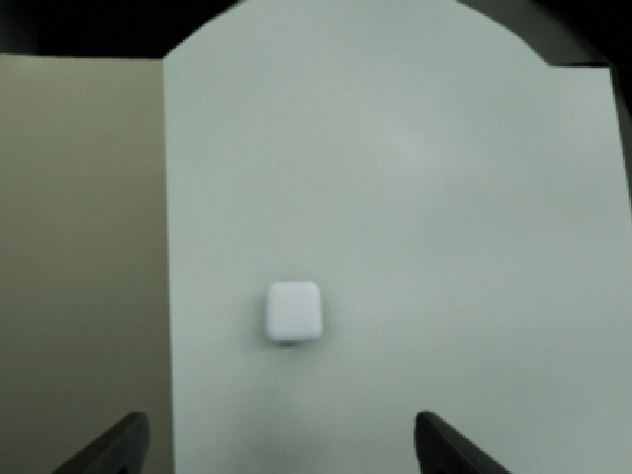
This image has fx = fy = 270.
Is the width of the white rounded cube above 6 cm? no
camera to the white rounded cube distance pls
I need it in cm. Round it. around 15 cm
